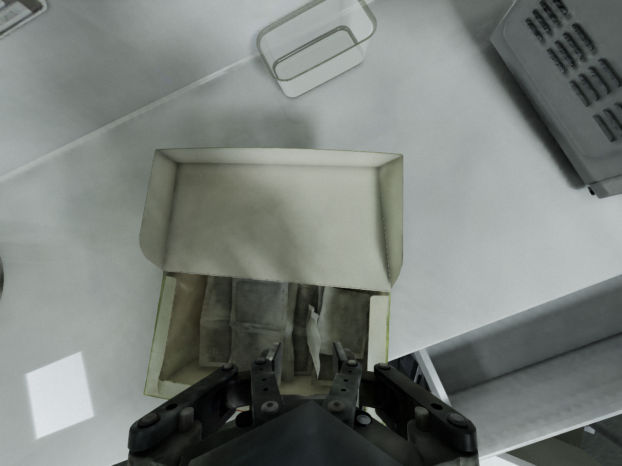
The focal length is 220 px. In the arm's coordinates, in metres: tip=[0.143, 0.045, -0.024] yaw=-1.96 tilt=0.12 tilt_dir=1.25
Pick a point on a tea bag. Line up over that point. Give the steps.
Tea bag: at (314, 344)
Going straight down, the gripper lands at: (313, 334)
Offset right in the picture ≈ 0.001 m
Offset up in the picture ≈ -0.009 m
Picture right, in the arm's axes = (cos(yaw), sin(yaw)) = (cos(-1.96), sin(-1.96)) = (-0.379, -0.925)
Picture up, in the arm's axes = (-sin(yaw), cos(yaw)) = (0.925, -0.379)
Move = offset right · picture right + offset up · picture up = 0.001 · (-0.379, -0.925) + (-0.009) · (0.925, -0.379) = (-0.009, 0.002) m
Target = tip + move = (0.143, 0.045) + (-0.009, 0.002) = (0.134, 0.047) m
Length of the move = √((-0.009)² + 0.002²) = 0.009 m
Lined up before moving (within 0.02 m)? 0.009 < 0.02, so yes
